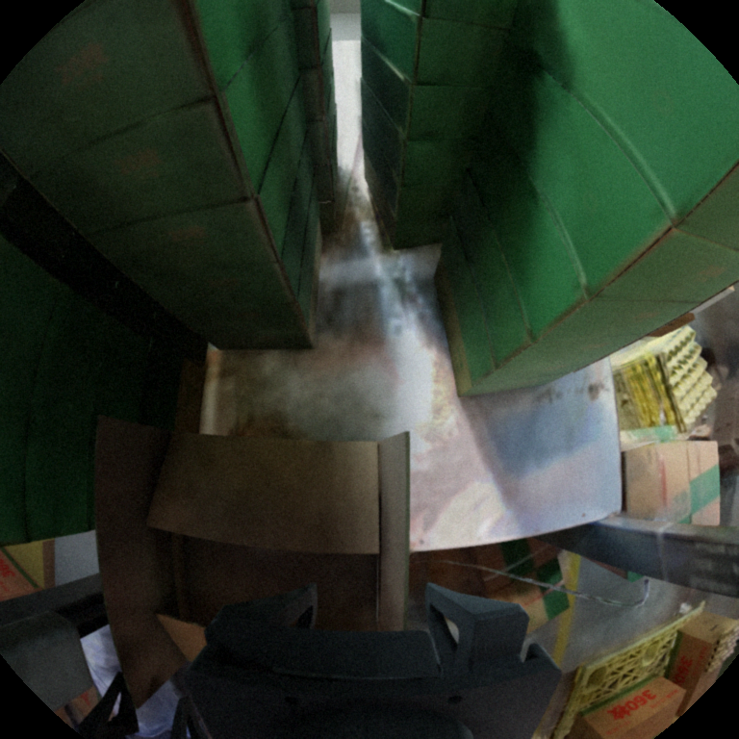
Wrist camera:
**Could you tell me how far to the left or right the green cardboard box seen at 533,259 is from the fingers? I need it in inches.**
Right by 5.5 inches.

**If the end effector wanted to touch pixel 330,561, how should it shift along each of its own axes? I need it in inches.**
Left by 1.3 inches; down by 1.1 inches; forward by 3.8 inches.

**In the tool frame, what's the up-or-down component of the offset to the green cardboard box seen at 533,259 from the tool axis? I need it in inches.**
Up by 8.9 inches.

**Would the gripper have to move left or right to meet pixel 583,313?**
Right.

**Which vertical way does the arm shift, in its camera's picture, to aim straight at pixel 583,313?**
Up.

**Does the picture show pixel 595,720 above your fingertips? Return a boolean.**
False.

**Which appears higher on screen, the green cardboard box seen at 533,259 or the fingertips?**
The green cardboard box seen at 533,259.

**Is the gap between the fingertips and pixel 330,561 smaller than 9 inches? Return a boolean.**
True

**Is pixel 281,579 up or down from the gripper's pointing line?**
Down.

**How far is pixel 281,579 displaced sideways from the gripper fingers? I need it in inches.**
Left by 3.0 inches.

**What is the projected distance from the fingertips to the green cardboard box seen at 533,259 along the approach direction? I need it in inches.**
~2.8 inches.

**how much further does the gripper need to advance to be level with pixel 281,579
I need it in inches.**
~3.6 inches.

